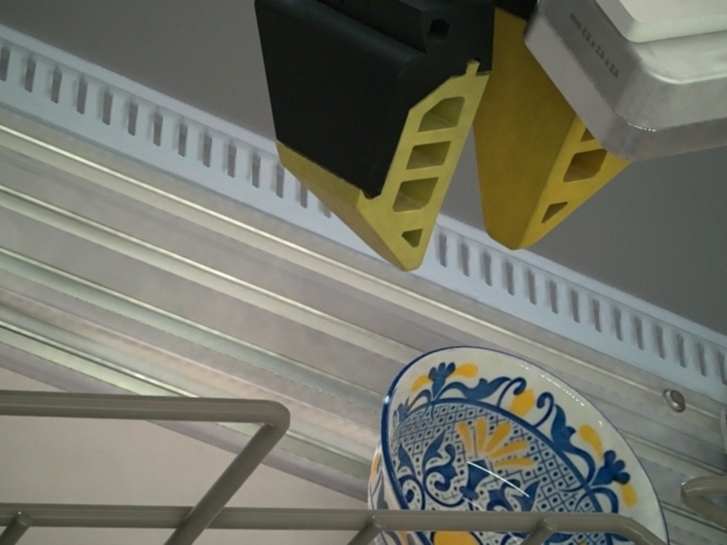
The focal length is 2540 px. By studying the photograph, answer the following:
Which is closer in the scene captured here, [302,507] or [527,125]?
[527,125]

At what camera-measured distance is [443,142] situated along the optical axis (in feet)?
1.883

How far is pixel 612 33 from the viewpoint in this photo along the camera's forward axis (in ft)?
1.651

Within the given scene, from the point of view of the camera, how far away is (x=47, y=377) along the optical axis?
34.97 inches

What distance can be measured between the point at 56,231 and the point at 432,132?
0.382m

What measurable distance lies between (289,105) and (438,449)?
36.6 centimetres

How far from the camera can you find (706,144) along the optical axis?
0.521 meters

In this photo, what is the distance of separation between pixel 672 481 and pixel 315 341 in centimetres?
16.7

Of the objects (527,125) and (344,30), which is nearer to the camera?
(344,30)

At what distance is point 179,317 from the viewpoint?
932 millimetres

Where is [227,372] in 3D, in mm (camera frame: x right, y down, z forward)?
(-50, 37, 928)

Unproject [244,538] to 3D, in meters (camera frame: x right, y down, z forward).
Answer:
(-0.042, 0.093, 0.885)

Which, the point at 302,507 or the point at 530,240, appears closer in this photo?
the point at 530,240

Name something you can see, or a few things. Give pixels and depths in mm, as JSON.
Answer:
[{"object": "grey wire dish rack", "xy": [212, 504], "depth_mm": 643}]

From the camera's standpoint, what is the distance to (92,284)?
3.014ft

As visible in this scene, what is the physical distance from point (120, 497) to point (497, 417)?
152 mm

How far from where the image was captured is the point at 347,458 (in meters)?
0.948

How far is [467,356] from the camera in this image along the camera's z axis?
0.920 meters
